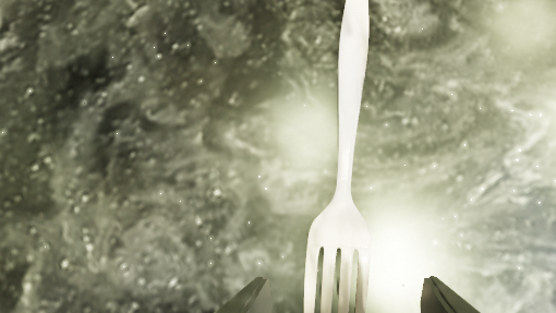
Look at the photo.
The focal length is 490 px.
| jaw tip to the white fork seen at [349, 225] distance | 9 cm |
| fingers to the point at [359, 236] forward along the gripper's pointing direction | 6 cm |
